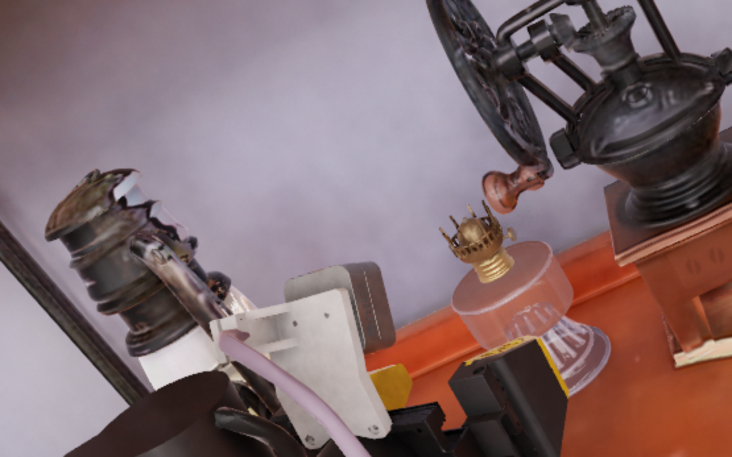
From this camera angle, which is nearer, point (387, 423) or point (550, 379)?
point (387, 423)

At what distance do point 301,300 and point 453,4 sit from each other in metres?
0.170

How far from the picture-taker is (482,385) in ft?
1.402

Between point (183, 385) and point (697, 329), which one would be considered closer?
point (183, 385)

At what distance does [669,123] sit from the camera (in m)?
0.456

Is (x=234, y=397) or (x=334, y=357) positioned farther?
(x=334, y=357)

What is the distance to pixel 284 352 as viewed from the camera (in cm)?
44.8

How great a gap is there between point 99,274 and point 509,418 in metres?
0.237

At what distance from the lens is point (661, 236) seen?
18.86 inches

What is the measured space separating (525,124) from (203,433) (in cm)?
25.5

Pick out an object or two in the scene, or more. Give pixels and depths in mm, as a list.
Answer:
- brass burner (493, 254): 558 mm
- black coffee grinder (704, 256): 485 mm

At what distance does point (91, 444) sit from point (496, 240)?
0.262 metres

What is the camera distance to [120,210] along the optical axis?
0.534 meters

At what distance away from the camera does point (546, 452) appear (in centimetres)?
44.3

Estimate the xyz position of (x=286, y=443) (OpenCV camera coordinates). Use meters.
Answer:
(-0.029, 0.079, 0.361)

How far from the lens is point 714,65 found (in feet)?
1.558

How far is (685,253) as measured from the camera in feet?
1.594

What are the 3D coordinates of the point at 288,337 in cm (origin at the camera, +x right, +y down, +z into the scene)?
(-3.5, 5.0, 44.5)
